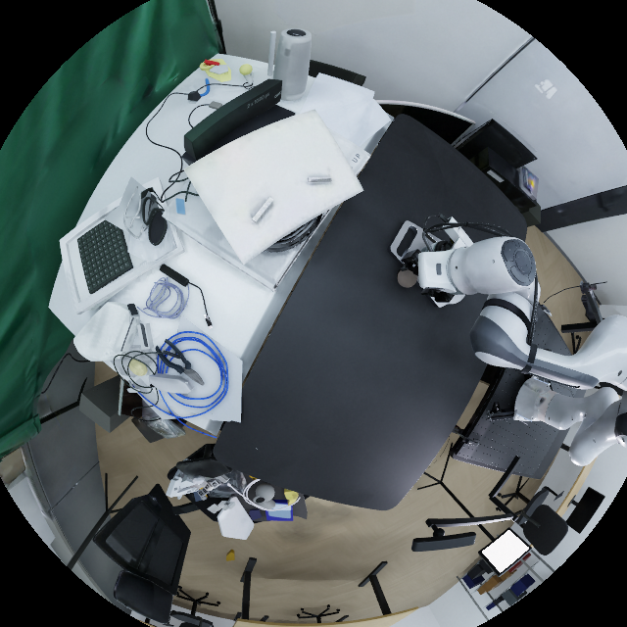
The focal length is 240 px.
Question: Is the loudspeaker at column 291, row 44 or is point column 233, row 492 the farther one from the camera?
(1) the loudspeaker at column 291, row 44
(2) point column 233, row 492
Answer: 2

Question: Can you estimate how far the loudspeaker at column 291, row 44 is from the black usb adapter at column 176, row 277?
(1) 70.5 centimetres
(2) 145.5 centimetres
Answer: 1

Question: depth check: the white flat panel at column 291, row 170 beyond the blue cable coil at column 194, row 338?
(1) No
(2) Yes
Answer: 1

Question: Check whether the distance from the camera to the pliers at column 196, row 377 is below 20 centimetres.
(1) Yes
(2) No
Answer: 2

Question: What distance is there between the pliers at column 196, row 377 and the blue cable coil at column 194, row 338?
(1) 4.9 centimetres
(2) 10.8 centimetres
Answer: 2

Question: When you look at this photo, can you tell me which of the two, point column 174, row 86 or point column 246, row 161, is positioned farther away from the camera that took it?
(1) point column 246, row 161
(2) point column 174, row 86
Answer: 2

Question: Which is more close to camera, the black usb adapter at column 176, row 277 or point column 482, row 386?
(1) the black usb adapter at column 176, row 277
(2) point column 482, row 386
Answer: 1

